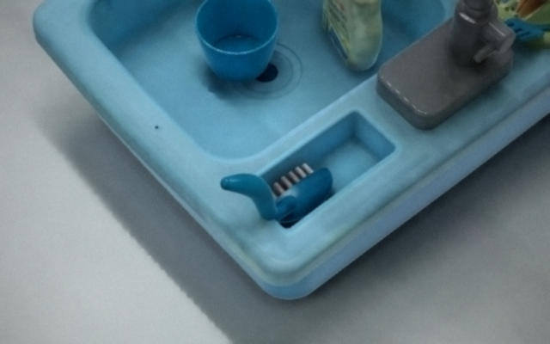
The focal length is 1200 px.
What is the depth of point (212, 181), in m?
0.724
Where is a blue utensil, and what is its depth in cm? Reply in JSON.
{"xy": [314, 187], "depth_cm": 73.4}
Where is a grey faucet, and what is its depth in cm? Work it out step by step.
Pixel: (436, 94)
Edges: (396, 111), (502, 21)
Size in the image = √((502 - 396)² + (111 - 21)²) = 139 px
Real size ≈ 8.5 cm
Distance from the camera = focal length · real size / size in the image = 1200 · 8.5 / 139 = 73.4 cm
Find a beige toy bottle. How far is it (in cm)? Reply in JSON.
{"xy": [356, 49], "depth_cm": 82.2}
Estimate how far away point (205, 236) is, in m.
0.818
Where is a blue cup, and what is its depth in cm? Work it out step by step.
Pixel: (241, 47)
Edges: (199, 41), (276, 41)
Size in the image = 276 - 199 = 77 px
Real size ≈ 5.3 cm
Distance from the camera = focal length · real size / size in the image = 1200 · 5.3 / 77 = 82.6 cm
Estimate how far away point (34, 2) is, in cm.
93.5
